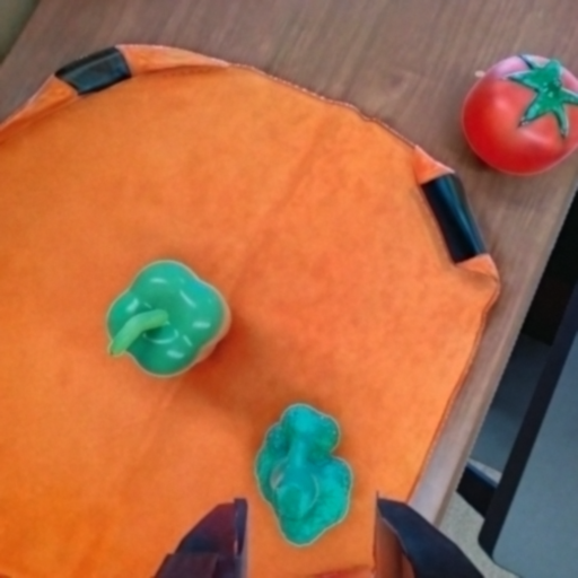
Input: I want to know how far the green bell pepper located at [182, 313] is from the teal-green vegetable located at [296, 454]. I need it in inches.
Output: 3.1 in.
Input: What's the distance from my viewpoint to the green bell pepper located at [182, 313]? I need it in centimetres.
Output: 15.0 cm.
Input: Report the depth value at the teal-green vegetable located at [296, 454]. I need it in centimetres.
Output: 16.3 cm.
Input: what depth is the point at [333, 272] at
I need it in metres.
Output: 0.207 m.
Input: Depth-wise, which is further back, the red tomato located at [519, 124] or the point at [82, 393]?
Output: The point at [82, 393].
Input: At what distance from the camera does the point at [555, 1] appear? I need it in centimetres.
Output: 22.9 cm.
